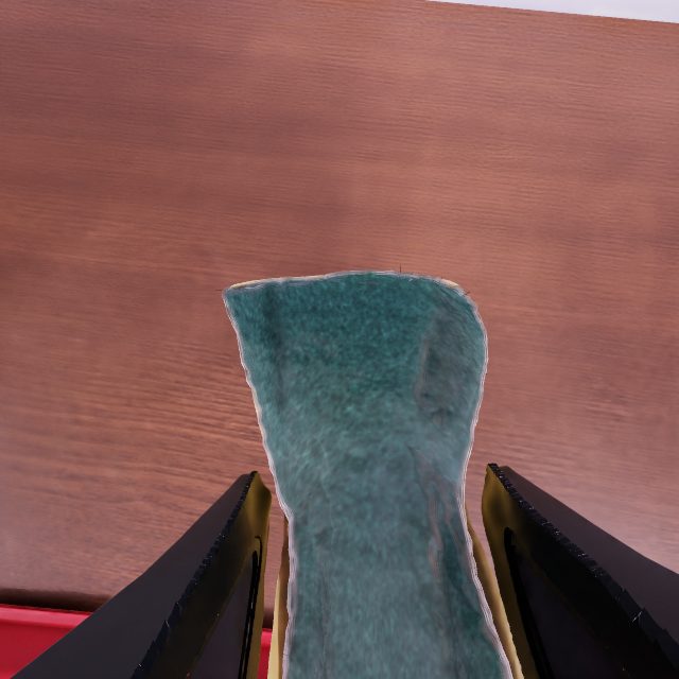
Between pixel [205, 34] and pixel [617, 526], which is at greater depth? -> Pixel [205, 34]
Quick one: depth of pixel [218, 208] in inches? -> 7.8 inches
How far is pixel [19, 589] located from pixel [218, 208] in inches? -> 7.4 inches
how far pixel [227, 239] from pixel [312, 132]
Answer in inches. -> 2.5 inches
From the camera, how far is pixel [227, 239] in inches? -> 7.7 inches
